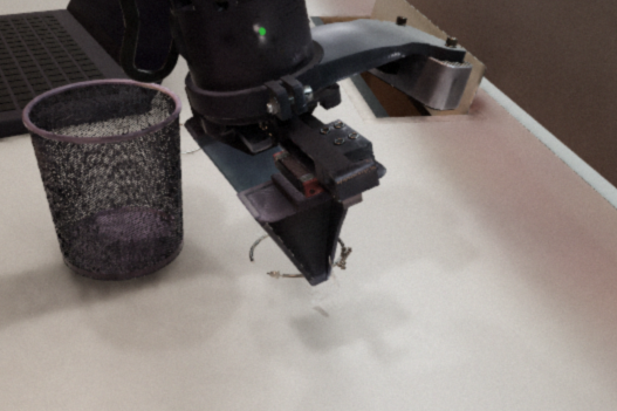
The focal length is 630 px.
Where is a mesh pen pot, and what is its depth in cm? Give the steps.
Pixel: (107, 255)
Edges: (101, 79), (105, 280)
Span in the image = √((105 − 101)² + (280 − 79)²) = 201 px
Real span ≈ 13.0 cm
Distance = focal length × real span / span in the image = 630 × 13.0 / 201 = 40.7 cm
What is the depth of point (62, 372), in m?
0.33
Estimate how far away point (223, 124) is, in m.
0.29
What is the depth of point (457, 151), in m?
0.56
